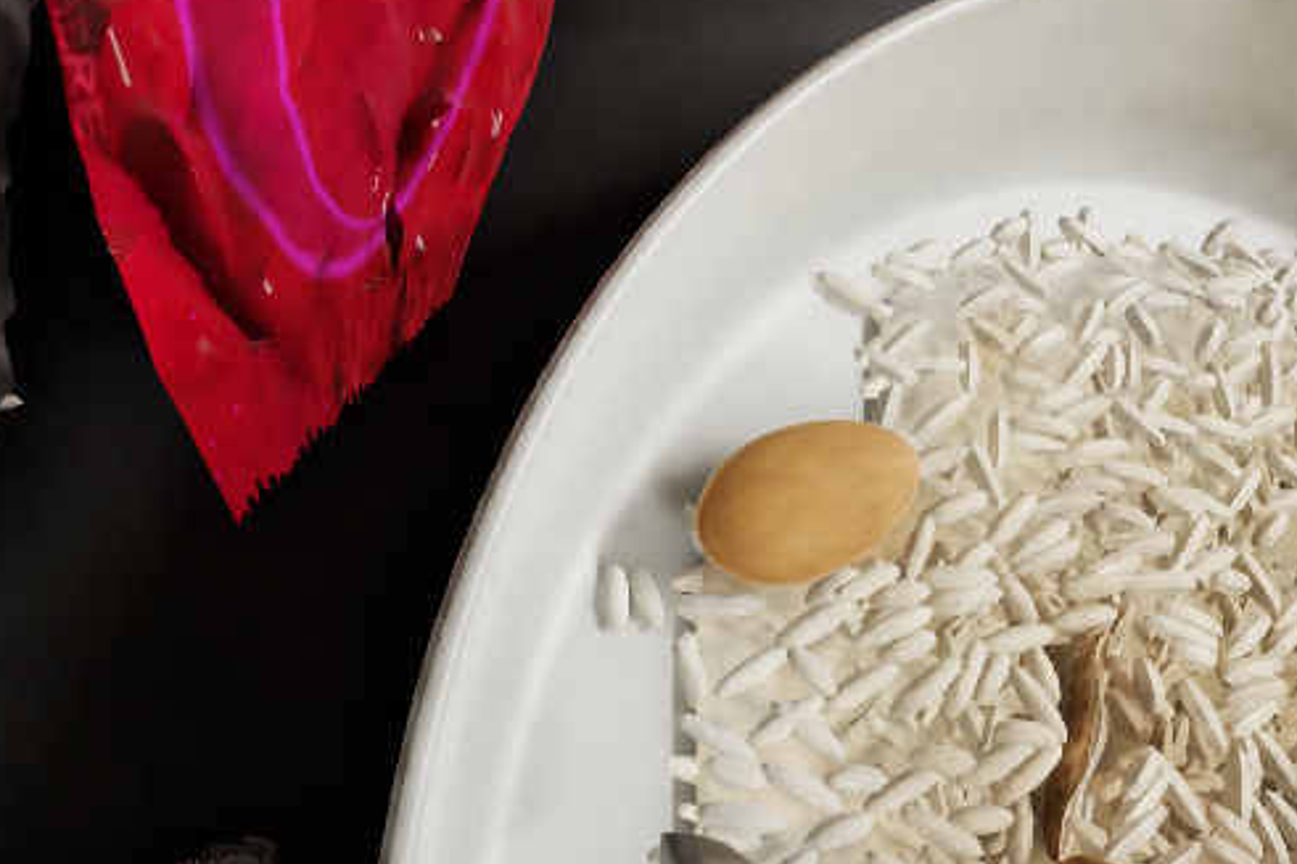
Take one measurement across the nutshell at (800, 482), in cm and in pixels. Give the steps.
Actual size ≈ 1.2 cm
Edges: (775, 430), (843, 567)
Size in the image = sqrt((843 - 775)^2 + (567 - 430)^2) = 153 px
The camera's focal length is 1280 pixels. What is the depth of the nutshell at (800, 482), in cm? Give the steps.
Depth = focal length * actual size / size in the image = 1280 * 1.2 / 153 = 10.0 cm
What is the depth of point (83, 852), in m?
0.089
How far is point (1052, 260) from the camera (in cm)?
12.4
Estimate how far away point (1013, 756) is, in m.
0.103
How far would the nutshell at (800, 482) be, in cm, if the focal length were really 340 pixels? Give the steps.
Depth = focal length * actual size / size in the image = 340 * 1.2 / 153 = 2.7 cm
